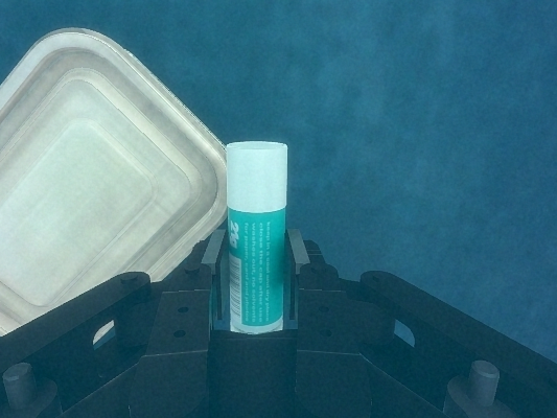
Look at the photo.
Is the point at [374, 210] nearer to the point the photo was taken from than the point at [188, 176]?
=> no
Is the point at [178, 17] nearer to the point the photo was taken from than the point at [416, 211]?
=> yes
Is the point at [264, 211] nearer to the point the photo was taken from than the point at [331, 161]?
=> yes
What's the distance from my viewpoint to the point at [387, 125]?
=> 253 mm
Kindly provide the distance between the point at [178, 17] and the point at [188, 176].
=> 114 mm
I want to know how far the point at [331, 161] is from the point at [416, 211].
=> 76 mm
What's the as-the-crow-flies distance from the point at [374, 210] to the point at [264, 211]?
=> 156 mm
